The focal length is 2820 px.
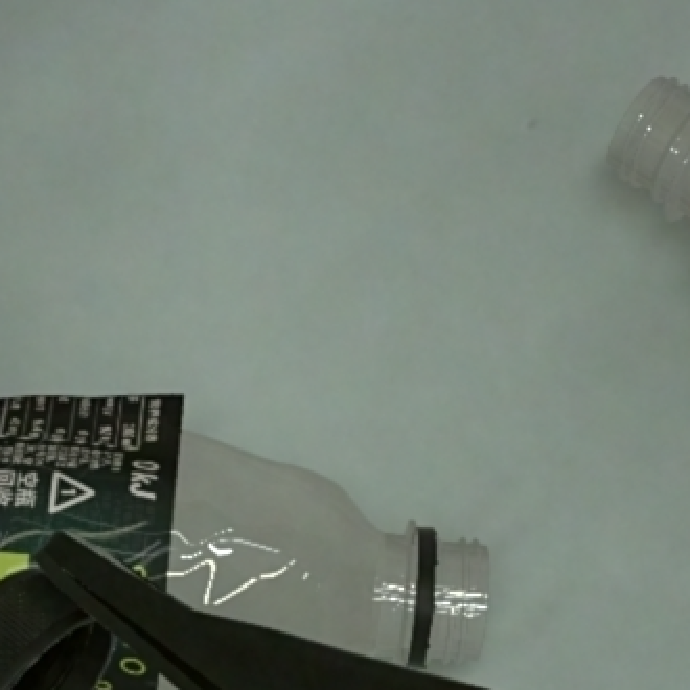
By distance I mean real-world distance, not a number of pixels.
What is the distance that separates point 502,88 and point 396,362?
0.090 m

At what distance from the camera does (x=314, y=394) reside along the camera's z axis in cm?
65.9

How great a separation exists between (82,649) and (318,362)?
277 millimetres

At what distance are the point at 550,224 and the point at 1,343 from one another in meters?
0.139

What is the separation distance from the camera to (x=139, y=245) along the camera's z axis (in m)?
0.679

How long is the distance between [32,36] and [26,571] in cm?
35.4

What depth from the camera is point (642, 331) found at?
0.678 metres

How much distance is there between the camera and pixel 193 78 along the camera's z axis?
71.0 centimetres

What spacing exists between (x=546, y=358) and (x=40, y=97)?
0.470 ft

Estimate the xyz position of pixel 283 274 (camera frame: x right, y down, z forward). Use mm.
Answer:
(-15, -17, 678)

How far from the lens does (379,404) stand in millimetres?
659

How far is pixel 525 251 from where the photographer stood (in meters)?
0.688

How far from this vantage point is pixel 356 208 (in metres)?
0.691

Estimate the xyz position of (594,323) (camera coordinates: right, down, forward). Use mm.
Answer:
(60, -5, 678)

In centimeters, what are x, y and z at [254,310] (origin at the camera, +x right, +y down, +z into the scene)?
(-2.2, -0.8, 67.1)

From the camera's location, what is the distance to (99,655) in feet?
1.282

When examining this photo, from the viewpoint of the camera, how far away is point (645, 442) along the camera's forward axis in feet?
2.165
